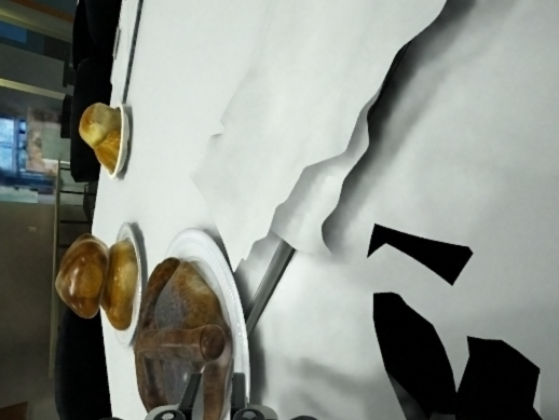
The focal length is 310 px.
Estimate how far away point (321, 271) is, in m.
0.154
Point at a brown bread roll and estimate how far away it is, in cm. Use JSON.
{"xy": [87, 249], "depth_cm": 41.9}
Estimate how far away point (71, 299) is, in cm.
41.6
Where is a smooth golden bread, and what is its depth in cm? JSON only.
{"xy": [100, 127], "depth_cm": 53.7}
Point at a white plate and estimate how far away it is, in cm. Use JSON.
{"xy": [120, 337], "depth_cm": 47.2}
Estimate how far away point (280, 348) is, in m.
0.177
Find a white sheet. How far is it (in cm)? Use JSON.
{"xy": [329, 89], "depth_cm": 13.9}
